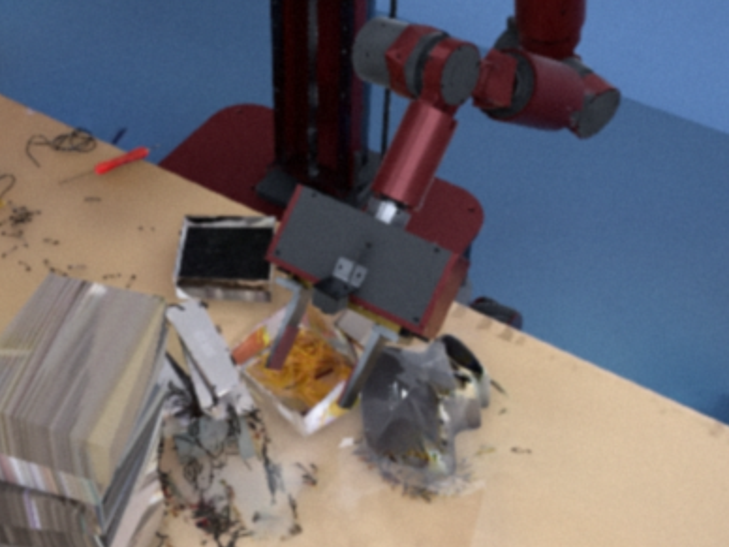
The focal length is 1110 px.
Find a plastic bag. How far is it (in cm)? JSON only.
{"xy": [425, 410], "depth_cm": 101.0}
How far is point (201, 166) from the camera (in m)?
1.92
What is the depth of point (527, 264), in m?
2.22
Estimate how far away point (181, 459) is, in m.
1.01
